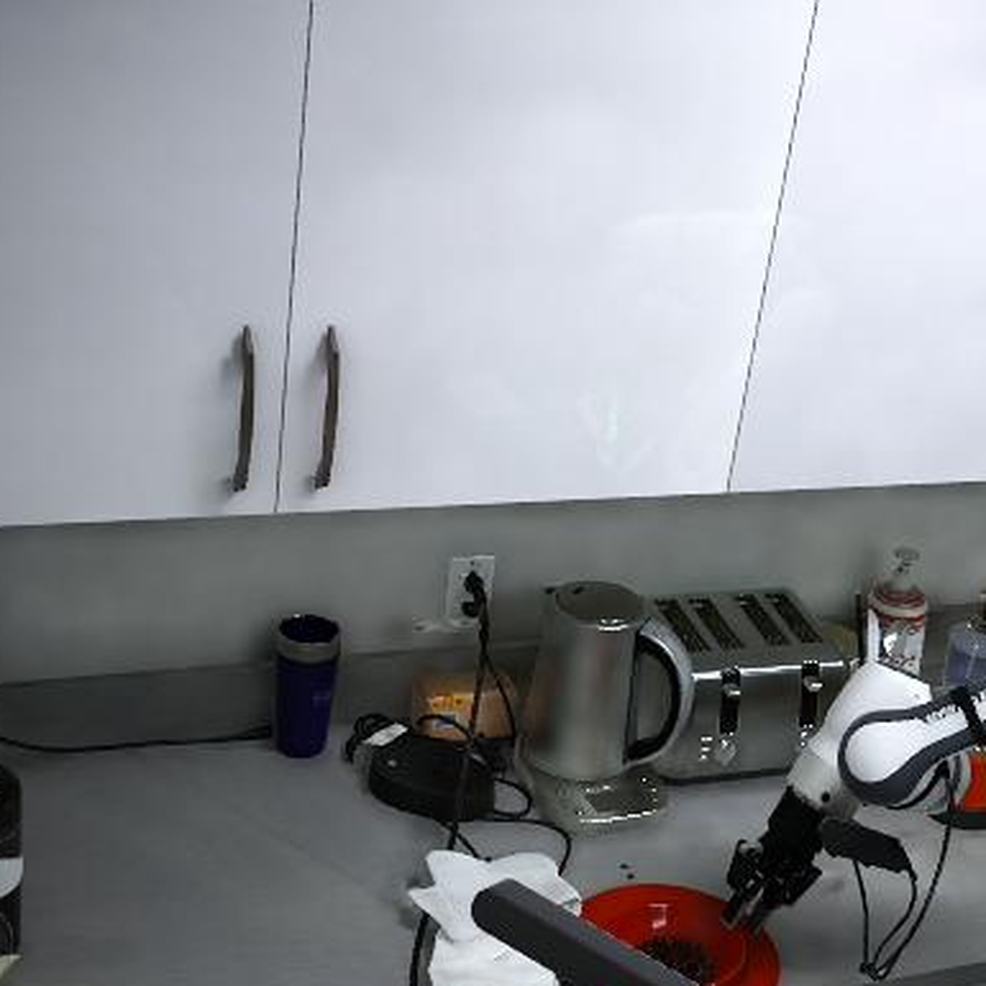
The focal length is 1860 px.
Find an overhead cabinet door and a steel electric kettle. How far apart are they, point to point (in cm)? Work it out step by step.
Overhead cabinet door: at (941, 321), depth ≈ 217.3 cm
Steel electric kettle: at (598, 638), depth ≈ 231.3 cm
Difference across the image ≈ 56.1 cm
Depth difference = 231.3 - 217.3 = 14.0 cm
Distance = √(difference across the image² + depth difference²) = √(56.1² + 14.0²) = 57.8 cm
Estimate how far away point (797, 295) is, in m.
2.070
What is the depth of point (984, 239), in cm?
214.7
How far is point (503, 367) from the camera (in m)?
1.952
